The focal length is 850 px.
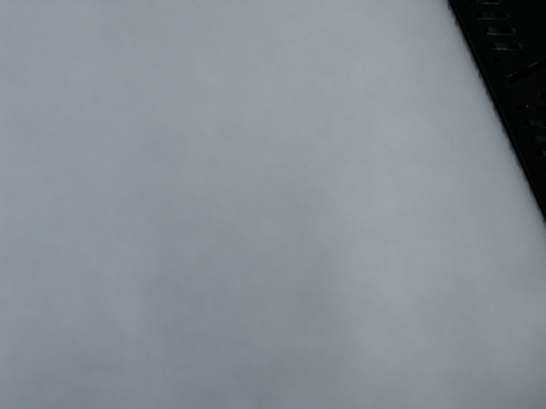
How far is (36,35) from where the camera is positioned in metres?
0.187

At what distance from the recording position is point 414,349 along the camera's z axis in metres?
0.249

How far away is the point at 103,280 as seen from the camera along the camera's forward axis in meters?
0.177

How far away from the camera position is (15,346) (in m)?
0.158

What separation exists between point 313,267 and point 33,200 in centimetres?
8.5

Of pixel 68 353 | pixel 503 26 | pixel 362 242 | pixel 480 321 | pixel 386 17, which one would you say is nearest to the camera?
pixel 68 353

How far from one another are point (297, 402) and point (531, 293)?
13.9 cm

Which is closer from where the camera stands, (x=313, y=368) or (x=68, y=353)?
(x=68, y=353)

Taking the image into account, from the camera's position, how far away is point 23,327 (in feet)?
0.526

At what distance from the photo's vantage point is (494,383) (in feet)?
0.900

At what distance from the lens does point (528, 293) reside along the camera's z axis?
0.312 m

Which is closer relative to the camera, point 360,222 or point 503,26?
point 360,222

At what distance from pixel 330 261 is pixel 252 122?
4.4cm

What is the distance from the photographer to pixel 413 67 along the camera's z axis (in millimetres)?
308

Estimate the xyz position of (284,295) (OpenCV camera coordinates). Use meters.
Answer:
(0.003, 0.023, 0.217)

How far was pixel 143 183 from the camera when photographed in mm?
195

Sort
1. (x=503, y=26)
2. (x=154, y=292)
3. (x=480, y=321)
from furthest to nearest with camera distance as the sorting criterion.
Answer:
(x=503, y=26)
(x=480, y=321)
(x=154, y=292)

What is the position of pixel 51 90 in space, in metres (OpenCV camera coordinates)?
(-0.049, -0.025, 0.185)

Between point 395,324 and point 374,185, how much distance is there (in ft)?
0.145

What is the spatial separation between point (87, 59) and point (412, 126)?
13.4cm

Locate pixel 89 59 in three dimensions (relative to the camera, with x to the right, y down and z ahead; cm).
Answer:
(-4.3, -3.4, 19.6)

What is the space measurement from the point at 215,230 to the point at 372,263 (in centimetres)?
6.1

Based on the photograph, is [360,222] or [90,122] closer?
[90,122]
